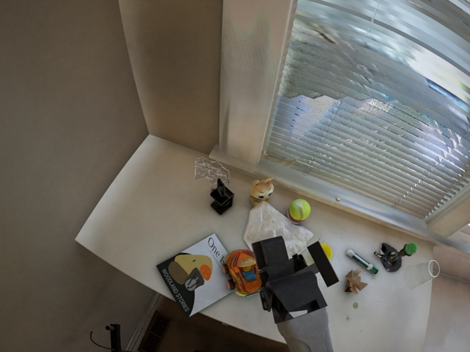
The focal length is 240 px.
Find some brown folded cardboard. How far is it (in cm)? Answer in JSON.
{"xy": [356, 283], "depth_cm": 53.1}
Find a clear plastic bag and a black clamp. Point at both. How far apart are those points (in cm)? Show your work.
Clear plastic bag: pixel (214, 168), depth ~ 66.8 cm
Black clamp: pixel (219, 206), depth ~ 70.3 cm
Gap in the image plane ~ 11.0 cm
Depth gap = 70.3 - 66.8 = 3.5 cm
Distance = sqrt(gap in the image plane**2 + depth gap**2) = sqrt(11.0**2 + 3.5**2) = 11.5 cm
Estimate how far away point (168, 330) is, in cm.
133.4
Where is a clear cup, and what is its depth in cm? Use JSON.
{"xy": [425, 273], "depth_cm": 50.8}
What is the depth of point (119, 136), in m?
0.688
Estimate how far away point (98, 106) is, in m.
0.550
